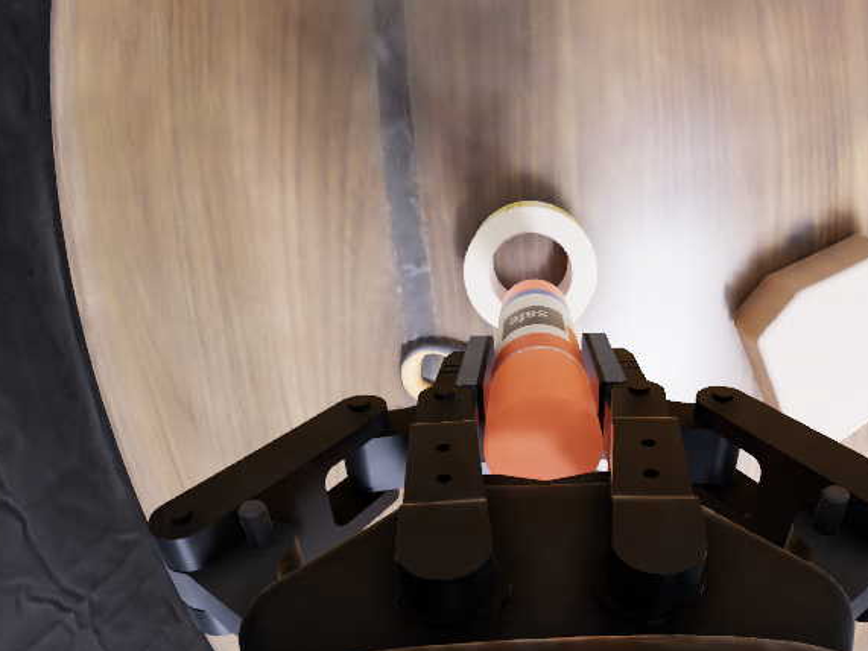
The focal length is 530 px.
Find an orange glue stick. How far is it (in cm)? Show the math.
Position in the image: (546, 317)
Edge pixels: (497, 330), (574, 327)
Apparent span = sqrt((574 - 497)^2 + (330 - 327)^2) = 77 px
Physical span ≈ 2.4 cm
Depth = focal length * physical span / apparent span = 530 * 2.4 / 77 = 16.5 cm
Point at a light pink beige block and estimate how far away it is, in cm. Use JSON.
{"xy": [824, 358], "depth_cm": 23.5}
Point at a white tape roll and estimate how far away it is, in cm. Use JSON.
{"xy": [558, 224], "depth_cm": 24.2}
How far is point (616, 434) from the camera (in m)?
0.09
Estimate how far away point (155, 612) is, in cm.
41.7
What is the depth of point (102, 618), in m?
0.34
